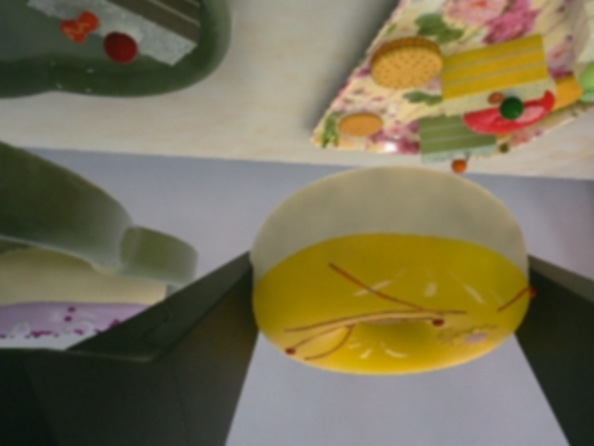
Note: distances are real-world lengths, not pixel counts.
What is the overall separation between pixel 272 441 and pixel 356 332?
401mm

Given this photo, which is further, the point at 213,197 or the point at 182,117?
the point at 213,197

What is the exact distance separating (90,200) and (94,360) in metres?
0.071

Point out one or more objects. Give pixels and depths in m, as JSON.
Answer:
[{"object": "yellow donut", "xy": [463, 288], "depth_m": 0.075}, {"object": "round cookie", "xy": [401, 59], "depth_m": 0.259}]

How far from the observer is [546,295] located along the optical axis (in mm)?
82

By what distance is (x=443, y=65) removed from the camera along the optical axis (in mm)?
275

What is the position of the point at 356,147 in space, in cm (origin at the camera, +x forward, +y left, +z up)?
(40.4, -6.0, 7.3)

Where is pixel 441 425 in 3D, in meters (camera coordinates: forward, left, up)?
(0.490, -0.176, -0.243)

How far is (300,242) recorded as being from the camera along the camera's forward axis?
0.270ft

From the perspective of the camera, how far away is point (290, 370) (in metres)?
0.466

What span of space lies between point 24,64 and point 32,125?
4.61 inches

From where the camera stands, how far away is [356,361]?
10.8 cm

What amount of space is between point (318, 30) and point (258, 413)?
37.7 cm

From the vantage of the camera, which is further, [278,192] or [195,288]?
[278,192]

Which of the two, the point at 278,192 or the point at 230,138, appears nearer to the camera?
the point at 230,138

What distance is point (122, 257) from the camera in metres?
0.133

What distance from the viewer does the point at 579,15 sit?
0.709ft

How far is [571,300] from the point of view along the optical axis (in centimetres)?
7.5
